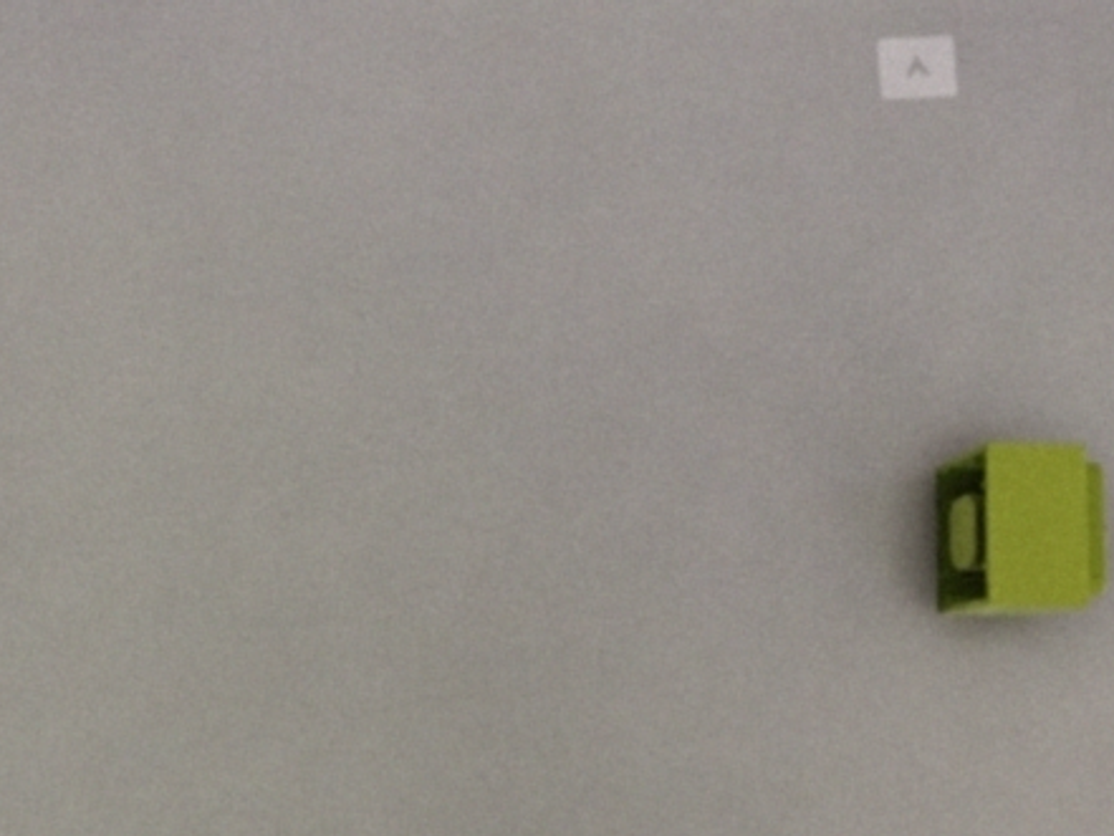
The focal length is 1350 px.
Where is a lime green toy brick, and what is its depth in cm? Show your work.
Pixel: (999, 503)
Opposite edges: (1020, 442), (1020, 615)
Size in pixels = 615 − 442 = 173 px
Actual size ≈ 3.5 cm
Depth = focal length × actual size ÷ size in pixels = 1350 × 3.5 ÷ 173 = 27.3 cm
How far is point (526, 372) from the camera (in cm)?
29.6
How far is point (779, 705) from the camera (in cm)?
28.9
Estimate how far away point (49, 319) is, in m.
0.297
